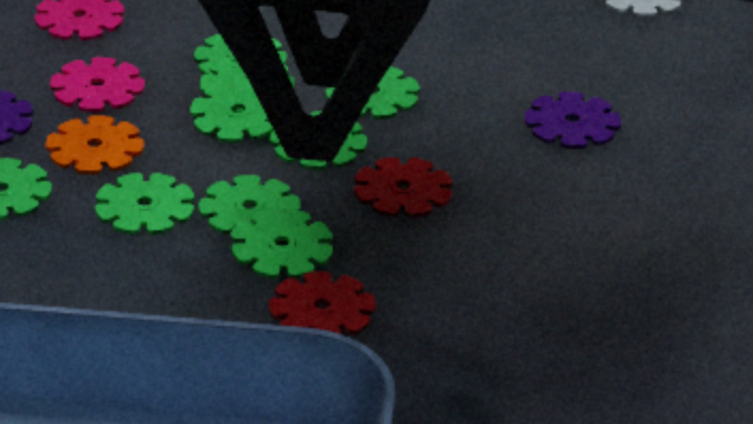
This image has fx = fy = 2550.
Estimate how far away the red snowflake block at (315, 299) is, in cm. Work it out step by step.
Actual size ≈ 3.1 cm
Opposite edges: (275, 294), (374, 308)
Size in the image = √((374 − 275)² + (308 − 294)²) = 100 px
Depth = focal length × actual size ÷ size in the image = 2550 × 3.1 ÷ 100 = 79.0 cm
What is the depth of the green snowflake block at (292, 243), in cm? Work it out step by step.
Actual size ≈ 2.9 cm
Opposite edges: (234, 243), (327, 243)
Size in the image = 327 − 234 = 93 px
Depth = focal length × actual size ÷ size in the image = 2550 × 2.9 ÷ 93 = 79.5 cm
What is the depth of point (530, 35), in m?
0.909
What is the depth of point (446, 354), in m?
0.756
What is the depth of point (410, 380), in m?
0.746
